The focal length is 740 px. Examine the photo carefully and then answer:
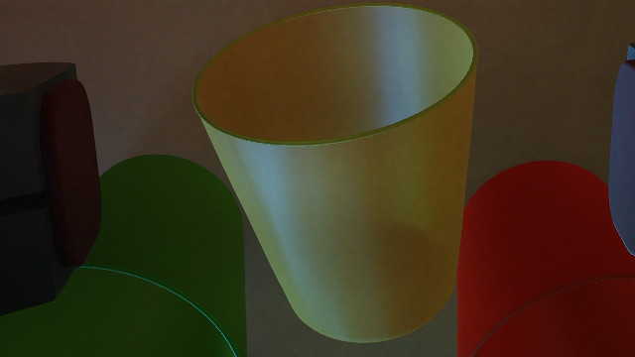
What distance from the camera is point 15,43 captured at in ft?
0.80

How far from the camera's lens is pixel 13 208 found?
0.384ft

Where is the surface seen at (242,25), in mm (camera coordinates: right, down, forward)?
(-24, -49, 238)

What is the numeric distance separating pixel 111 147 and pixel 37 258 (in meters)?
0.15

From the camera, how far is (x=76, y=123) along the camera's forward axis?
0.13 m

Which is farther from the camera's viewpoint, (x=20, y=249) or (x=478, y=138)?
(x=478, y=138)

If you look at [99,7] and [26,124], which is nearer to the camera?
[26,124]

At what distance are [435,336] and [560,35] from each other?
0.418ft

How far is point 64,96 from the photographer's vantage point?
125mm

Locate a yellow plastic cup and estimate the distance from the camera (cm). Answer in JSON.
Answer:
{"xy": [333, 121], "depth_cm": 25.2}

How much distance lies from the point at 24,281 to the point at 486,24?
168 millimetres

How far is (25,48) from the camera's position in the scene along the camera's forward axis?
24.4cm

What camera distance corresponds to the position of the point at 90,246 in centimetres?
13.7

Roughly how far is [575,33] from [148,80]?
13.9 cm

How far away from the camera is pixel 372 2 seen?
0.764 feet

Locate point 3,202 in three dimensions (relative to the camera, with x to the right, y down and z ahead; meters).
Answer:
(-0.051, 0.004, 0.120)

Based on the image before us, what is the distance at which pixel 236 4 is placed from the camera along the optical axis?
0.23 meters

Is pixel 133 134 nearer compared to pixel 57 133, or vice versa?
pixel 57 133
